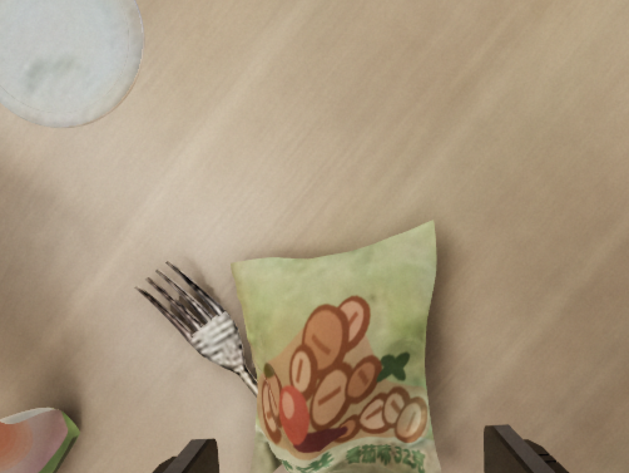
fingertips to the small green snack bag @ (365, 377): 4.2 centimetres
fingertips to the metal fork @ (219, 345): 9.5 centimetres
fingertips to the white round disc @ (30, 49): 22.4 centimetres
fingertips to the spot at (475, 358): 9.5 centimetres
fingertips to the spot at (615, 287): 15.5 centimetres
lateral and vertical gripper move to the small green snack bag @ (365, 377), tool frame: right by 0.6 centimetres; up by 1.5 centimetres
